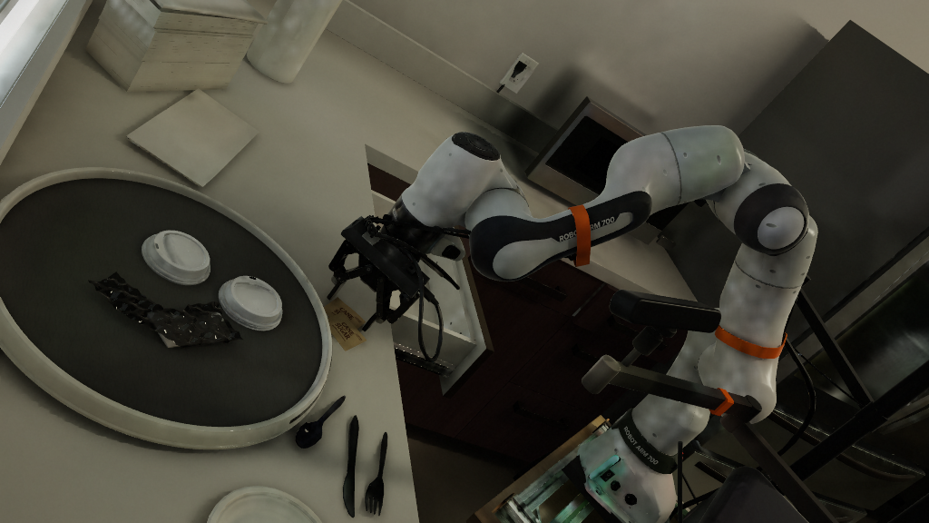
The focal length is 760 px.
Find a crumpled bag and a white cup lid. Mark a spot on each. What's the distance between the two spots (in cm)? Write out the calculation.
Crumpled bag: at (184, 322), depth ≈ 92.8 cm
White cup lid: at (182, 259), depth ≈ 100.2 cm
Difference across the image ≈ 8.3 cm
Depth difference = 100.2 − 92.8 = 7.4 cm
Distance = √(difference across the image² + depth difference²) = √(8.3² + 7.4²) = 11.1 cm
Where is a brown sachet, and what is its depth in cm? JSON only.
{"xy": [355, 317], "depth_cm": 120.2}
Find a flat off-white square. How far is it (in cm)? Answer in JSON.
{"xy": [195, 153], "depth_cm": 125.3}
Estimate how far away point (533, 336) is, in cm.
221.4
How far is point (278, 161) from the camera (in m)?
1.43
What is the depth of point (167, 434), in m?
0.81
